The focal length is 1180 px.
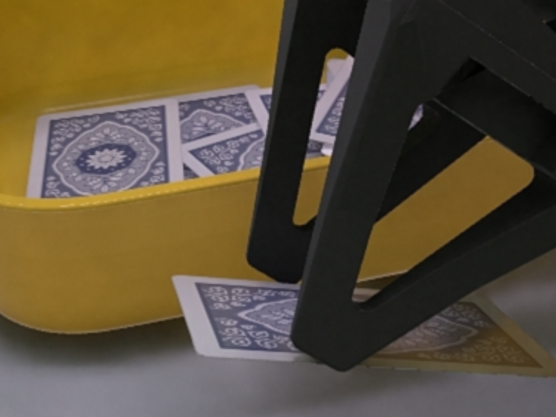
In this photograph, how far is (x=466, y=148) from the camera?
1.020 ft

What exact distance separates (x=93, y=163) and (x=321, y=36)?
0.17m

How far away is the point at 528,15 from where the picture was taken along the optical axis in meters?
0.22

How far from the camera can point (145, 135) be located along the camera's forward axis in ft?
1.49

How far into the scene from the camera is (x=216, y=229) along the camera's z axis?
14.05 inches

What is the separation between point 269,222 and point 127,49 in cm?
20.2

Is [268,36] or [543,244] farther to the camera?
[268,36]

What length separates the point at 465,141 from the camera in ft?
1.02

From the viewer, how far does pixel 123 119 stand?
1.536ft

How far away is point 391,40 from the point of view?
0.714ft

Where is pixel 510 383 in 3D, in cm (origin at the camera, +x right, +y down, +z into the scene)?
(7.1, 5.4, 36.1)

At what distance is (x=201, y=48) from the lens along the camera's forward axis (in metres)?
0.49

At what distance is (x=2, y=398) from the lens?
1.168ft

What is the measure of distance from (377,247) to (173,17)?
154mm

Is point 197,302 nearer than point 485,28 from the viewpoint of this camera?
No

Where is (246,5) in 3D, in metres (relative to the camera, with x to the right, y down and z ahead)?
(-0.013, -0.084, 0.490)

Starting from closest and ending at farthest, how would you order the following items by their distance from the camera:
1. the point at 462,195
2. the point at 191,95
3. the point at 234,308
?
the point at 234,308 < the point at 462,195 < the point at 191,95

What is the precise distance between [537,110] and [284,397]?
0.505 ft

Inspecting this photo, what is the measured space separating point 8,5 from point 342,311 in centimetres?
26.3

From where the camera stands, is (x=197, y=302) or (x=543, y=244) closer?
(x=543, y=244)

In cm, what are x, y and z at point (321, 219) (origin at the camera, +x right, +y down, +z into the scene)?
(0.9, 0.2, 24.1)

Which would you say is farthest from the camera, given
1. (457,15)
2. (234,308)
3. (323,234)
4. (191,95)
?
(191,95)

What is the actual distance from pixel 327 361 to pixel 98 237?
116 millimetres
